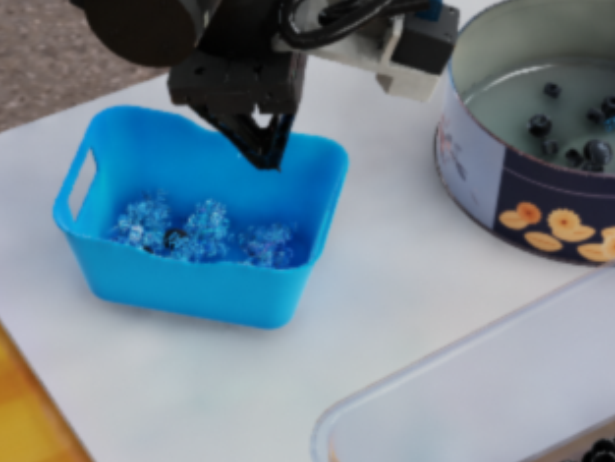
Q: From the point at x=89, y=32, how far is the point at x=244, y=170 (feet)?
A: 3.2
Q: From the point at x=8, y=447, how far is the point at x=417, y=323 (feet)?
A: 0.8
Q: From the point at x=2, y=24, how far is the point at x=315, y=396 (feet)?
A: 3.6
